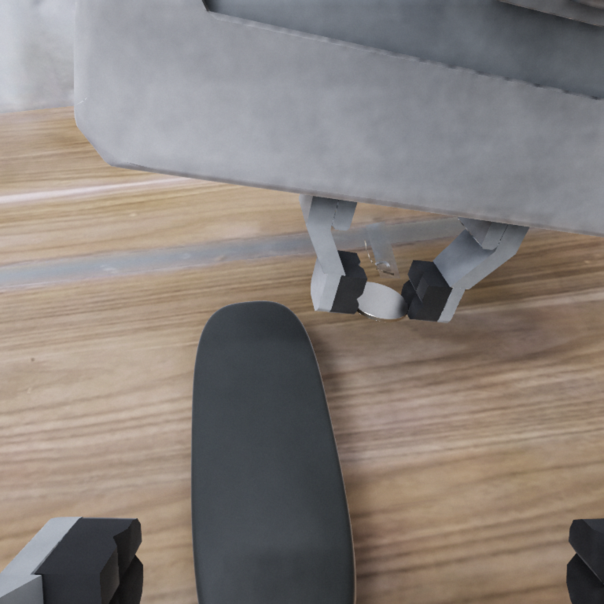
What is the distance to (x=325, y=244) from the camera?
152 mm

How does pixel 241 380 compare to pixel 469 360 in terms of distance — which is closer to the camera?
pixel 241 380

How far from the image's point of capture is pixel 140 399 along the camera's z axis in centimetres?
24.8

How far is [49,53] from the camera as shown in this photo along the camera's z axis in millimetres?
464

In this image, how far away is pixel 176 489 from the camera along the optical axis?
0.214 metres

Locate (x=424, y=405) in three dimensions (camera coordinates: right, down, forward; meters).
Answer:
(0.060, 0.051, 0.236)

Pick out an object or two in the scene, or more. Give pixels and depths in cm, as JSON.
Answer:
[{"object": "dark grey glasses case", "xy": [278, 426], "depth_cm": 18.9}]

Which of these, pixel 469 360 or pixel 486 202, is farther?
pixel 469 360

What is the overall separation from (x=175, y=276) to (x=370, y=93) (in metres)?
0.219

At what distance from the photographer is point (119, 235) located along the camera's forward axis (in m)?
0.346

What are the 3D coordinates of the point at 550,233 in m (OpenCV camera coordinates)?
(0.164, -0.045, 0.317)

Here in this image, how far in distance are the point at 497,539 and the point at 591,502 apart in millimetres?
44

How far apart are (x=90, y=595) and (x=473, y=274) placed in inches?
5.60

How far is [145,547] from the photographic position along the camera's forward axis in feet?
0.651

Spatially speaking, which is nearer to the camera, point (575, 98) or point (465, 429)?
point (575, 98)

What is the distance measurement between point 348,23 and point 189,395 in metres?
0.190

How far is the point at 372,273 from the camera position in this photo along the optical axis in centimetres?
30.2

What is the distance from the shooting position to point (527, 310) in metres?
0.273
